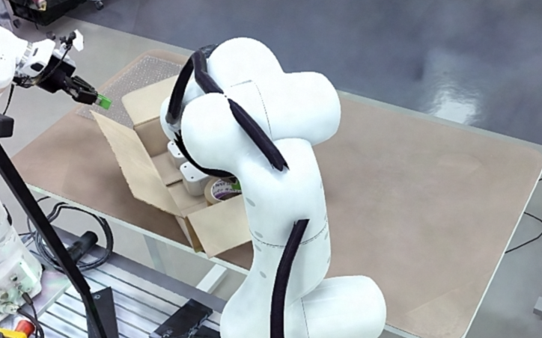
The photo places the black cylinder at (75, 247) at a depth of 5.9 ft.
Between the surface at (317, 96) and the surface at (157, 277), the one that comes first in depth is the surface at (317, 96).
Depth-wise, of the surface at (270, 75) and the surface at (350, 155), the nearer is the surface at (270, 75).
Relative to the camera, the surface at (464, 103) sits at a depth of 10.8 ft.
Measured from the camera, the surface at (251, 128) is 3.2 ft away.
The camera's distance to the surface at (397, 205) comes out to 5.3 ft.
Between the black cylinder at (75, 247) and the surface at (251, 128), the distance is 3.1 ft.
